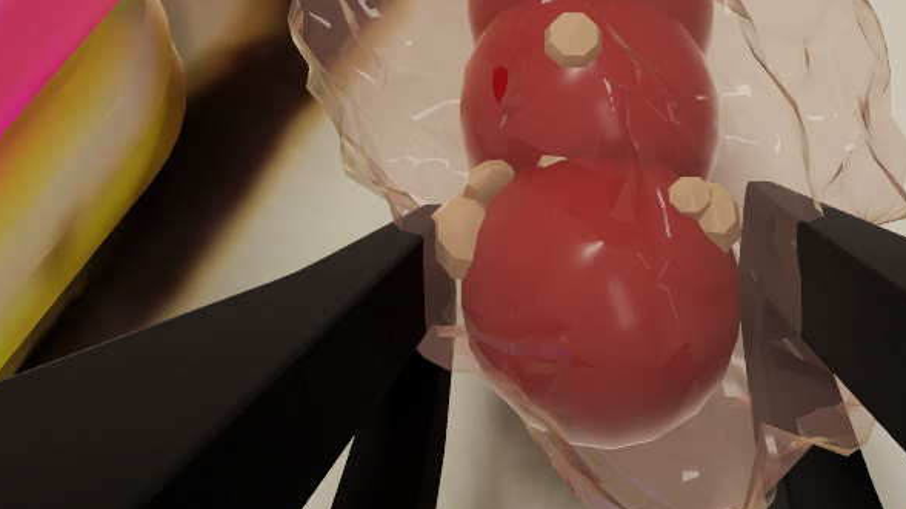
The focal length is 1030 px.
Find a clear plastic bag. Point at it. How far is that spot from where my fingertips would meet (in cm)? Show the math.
Where the fingertips would meet: pixel (596, 243), depth ≈ 11.3 cm
Clear plastic bag: pixel (622, 166), depth ≈ 8.5 cm
Forward = object depth - fingertip depth = 8.5 - 11.3 = -2.8 cm
Right of the fingertips ≈ 0.2 cm
Down from the fingertips ≈ -0.8 cm
Total distance = √(forward² + right² + down²) = √((-2.8)² + 0.2² + (-0.8)²) = 2.9 cm
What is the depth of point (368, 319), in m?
0.074
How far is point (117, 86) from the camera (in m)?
0.125
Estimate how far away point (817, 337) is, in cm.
8.0
